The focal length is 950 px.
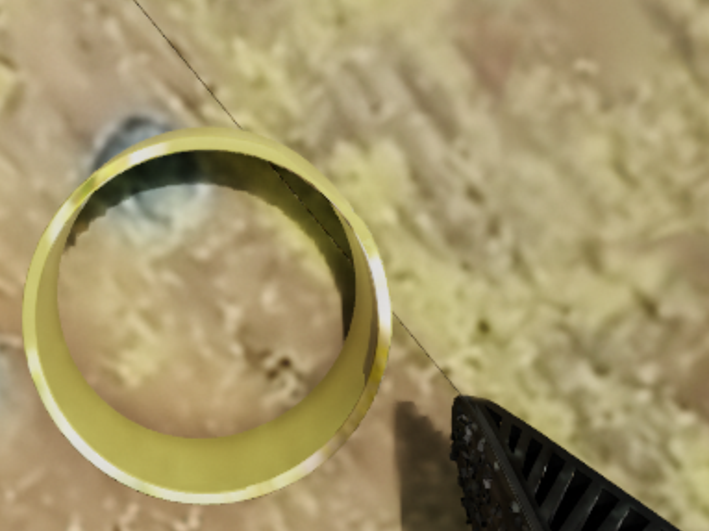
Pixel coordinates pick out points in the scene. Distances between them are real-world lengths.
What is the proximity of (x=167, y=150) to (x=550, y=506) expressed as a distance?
6.3cm

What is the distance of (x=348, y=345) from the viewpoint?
0.497 feet

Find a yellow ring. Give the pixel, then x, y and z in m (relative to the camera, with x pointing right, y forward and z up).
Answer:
(308, 424), at (-0.007, 0.146, -0.024)

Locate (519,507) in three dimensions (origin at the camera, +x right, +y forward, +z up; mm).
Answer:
(18, 113, -27)

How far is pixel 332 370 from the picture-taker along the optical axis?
15.4 cm

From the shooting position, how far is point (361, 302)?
0.483 feet

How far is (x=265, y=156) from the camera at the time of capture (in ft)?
0.415

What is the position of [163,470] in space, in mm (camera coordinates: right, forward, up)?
(-28, 139, -30)

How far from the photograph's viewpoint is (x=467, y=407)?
0.124 m

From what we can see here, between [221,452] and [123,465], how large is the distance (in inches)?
0.73

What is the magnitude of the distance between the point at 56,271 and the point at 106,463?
0.099 ft

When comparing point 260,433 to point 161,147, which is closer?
point 161,147

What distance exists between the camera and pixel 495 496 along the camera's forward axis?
120 mm

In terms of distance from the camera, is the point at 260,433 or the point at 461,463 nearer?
the point at 461,463

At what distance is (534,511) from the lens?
0.112 m

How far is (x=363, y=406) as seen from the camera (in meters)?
0.135
